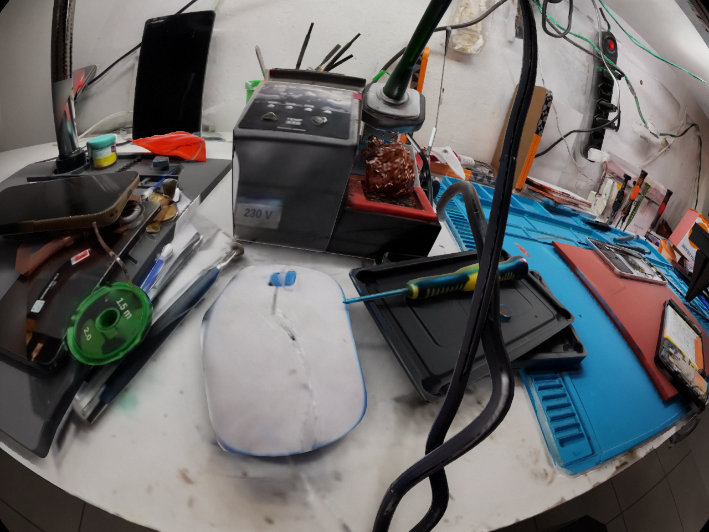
the green solder wick spool located at (94,327)/the phone located at (44,202) farther from lens	The phone.
more distant: the white mouse located at (281,380) or the black tablet located at (183,64)	The black tablet.
the surface at (175,80) or the surface at (220,363) in front	The surface at (220,363).
the surface at (448,158) depth from viewpoint	0.356 m.
